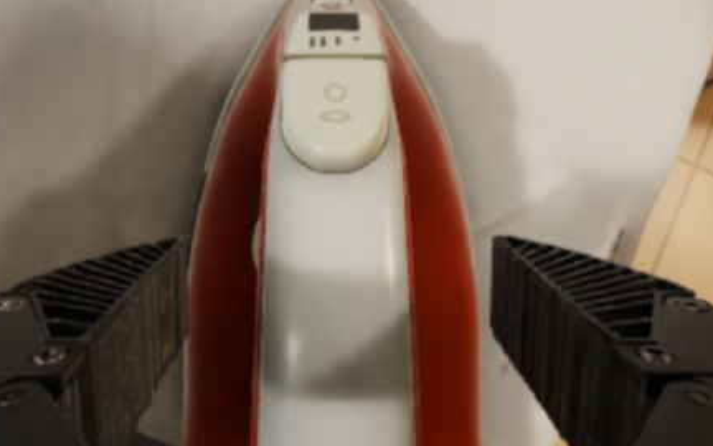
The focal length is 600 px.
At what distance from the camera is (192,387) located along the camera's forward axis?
208 mm

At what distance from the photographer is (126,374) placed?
0.11 m

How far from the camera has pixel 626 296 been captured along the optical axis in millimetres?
114

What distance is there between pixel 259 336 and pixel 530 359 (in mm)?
63

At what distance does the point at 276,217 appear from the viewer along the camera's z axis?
0.481ft

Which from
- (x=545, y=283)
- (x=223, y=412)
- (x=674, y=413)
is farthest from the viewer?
(x=223, y=412)

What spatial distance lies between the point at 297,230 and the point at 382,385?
1.61 inches

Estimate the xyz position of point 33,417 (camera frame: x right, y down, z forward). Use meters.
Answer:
(-0.039, 0.024, 0.072)

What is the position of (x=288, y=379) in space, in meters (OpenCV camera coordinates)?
(-0.016, 0.036, 0.139)

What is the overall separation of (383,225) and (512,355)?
0.04m

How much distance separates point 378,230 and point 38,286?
2.96 inches

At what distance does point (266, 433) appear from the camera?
14.2 centimetres

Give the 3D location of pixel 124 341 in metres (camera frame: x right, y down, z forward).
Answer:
(-0.042, 0.021, 0.107)

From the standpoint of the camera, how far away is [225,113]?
240 mm

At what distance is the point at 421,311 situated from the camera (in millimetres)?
200

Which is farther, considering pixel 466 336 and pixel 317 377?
pixel 466 336

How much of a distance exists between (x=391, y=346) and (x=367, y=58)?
2.87 inches

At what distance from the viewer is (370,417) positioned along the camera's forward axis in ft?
0.46

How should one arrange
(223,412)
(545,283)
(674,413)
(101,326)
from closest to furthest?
1. (674,413)
2. (101,326)
3. (545,283)
4. (223,412)

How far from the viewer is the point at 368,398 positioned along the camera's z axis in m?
0.14

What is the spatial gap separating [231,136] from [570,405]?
15.0 centimetres

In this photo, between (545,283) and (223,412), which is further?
(223,412)

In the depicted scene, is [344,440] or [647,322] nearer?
[647,322]
